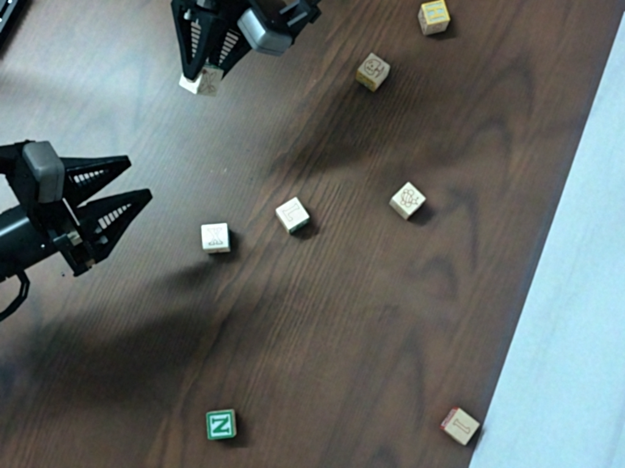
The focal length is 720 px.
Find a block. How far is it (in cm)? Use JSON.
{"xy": [217, 430], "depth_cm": 81.9}
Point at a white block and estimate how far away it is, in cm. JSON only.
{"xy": [212, 75], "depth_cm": 75.4}
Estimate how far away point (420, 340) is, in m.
0.873
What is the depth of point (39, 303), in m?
0.872
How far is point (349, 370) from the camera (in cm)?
86.4
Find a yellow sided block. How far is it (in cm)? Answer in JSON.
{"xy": [439, 15], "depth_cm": 92.6}
